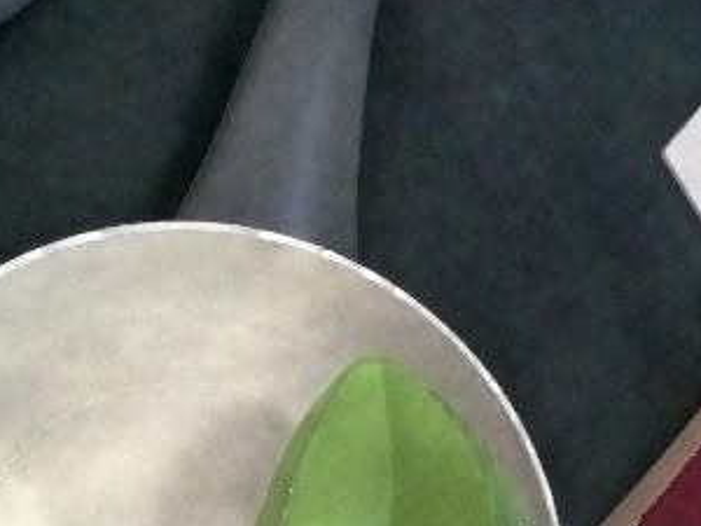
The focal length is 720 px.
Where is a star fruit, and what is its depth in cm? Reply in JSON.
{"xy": [354, 508], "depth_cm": 9.1}
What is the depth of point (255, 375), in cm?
13.0
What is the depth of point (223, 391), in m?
0.128
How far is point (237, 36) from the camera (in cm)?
13.8
